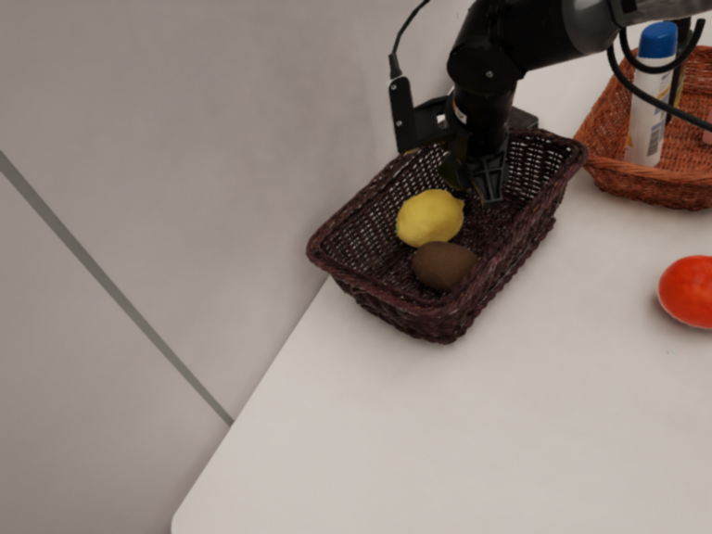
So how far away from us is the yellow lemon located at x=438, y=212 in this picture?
It's 60.8 centimetres away.

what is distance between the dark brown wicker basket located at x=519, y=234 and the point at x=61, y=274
~39.8 centimetres

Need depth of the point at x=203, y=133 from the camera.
43.4 centimetres from the camera.

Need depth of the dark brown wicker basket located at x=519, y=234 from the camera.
51.4 centimetres from the camera.

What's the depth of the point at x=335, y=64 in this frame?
The depth is 58.5 centimetres.

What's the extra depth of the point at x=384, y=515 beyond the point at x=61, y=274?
The point at x=384, y=515 is farther by 10.7 centimetres.

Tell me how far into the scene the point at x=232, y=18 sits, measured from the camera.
Somewhere near 43.4 centimetres.

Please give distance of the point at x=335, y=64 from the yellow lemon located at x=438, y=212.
They're about 20.5 centimetres apart.

